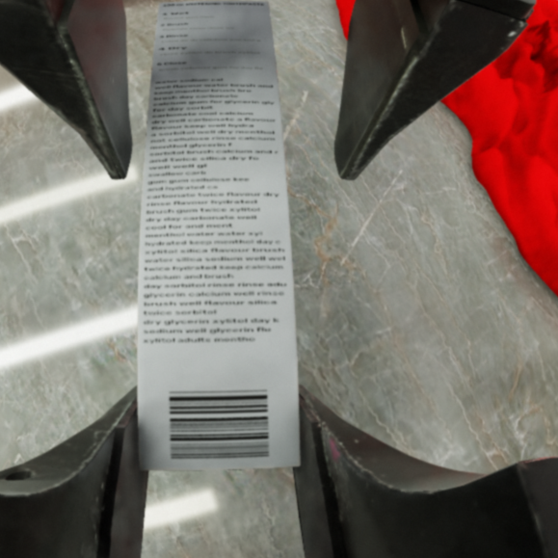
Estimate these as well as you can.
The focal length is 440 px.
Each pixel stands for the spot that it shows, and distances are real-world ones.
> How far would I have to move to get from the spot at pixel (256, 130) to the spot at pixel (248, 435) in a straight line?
9.1 centimeters.
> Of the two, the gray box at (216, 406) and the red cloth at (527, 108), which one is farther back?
The red cloth.
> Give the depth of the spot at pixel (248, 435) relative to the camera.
10.8 centimeters.
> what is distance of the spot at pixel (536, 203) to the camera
28.0 centimeters.
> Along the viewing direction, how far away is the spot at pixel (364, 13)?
11.2 centimeters.
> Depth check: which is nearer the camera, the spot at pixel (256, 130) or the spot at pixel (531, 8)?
The spot at pixel (531, 8).
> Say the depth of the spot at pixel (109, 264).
25.8 centimeters.
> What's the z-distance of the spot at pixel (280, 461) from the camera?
10.8 centimeters.
